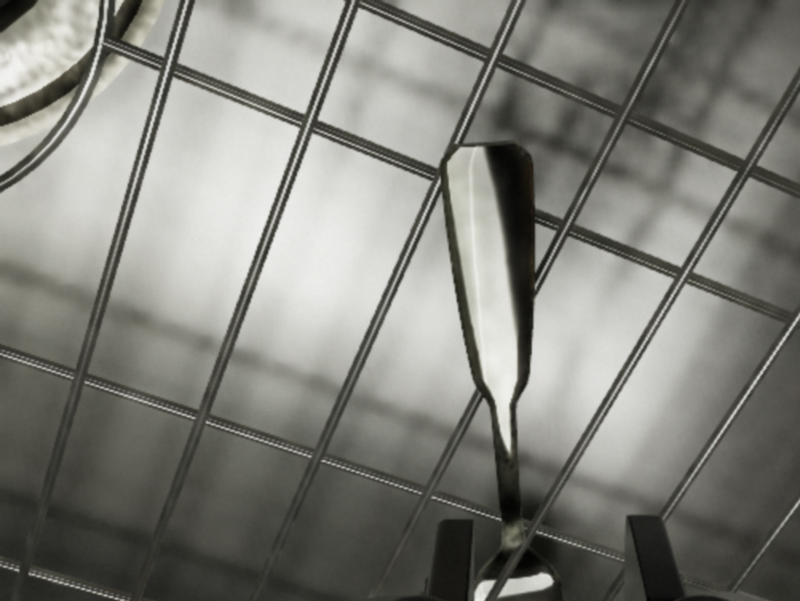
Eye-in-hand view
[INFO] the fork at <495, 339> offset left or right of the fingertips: 1.0 centimeters to the left.
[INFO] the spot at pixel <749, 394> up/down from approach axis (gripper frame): 2.0 centimeters up.
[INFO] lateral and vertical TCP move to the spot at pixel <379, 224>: 3.6 centimeters to the left, then 5.6 centimeters up.
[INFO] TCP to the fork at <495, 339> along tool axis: 3.3 centimeters.
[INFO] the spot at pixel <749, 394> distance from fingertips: 6.8 centimeters.
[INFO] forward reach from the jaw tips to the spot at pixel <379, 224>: 5.8 centimeters.
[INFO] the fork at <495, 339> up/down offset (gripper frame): 3.6 centimeters up.
